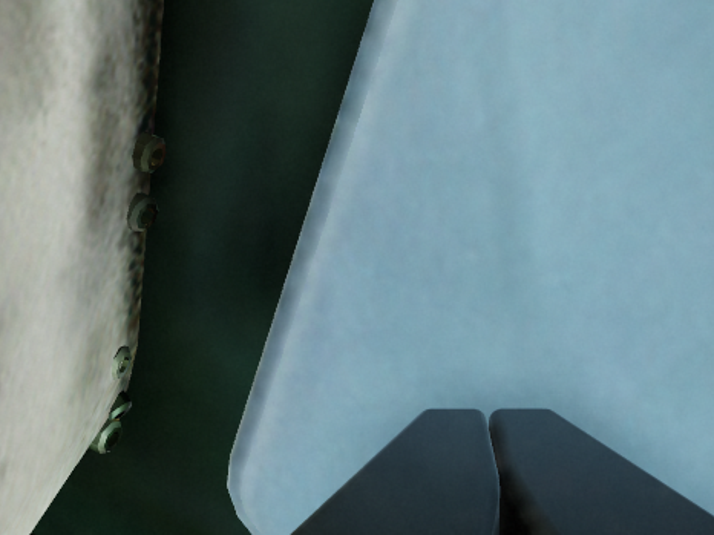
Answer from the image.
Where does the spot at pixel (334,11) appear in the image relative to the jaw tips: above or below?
Above.

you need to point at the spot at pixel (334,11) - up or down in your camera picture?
Up.

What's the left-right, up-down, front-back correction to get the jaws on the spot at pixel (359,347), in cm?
0.9 centimetres left, 0.4 centimetres up and 1.6 centimetres forward.

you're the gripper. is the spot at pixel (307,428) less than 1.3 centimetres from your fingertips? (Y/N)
N.

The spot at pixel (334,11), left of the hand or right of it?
Left.

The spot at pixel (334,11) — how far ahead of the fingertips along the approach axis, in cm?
4.4 centimetres.

